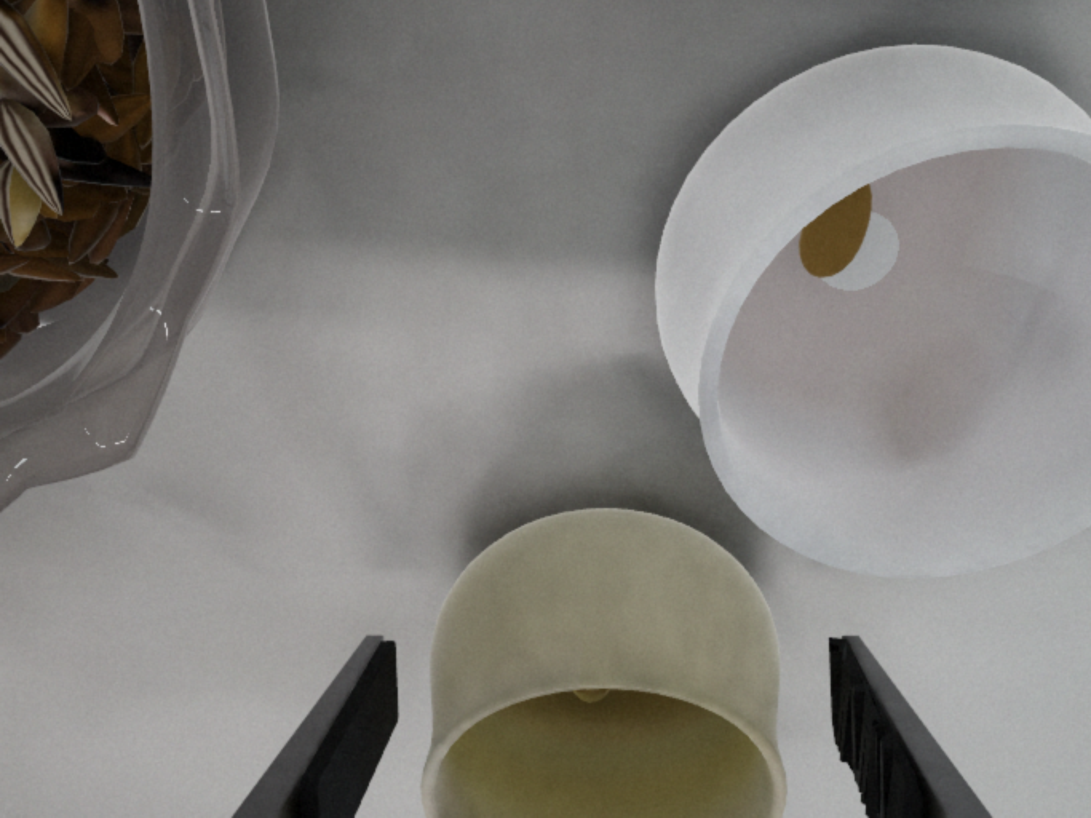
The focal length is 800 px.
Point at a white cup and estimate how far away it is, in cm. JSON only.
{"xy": [869, 432], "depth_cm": 15.9}
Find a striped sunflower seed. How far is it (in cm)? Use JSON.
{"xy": [45, 176], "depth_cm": 11.6}
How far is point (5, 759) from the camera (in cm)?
23.1
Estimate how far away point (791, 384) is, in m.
0.16
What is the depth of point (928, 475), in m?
0.14
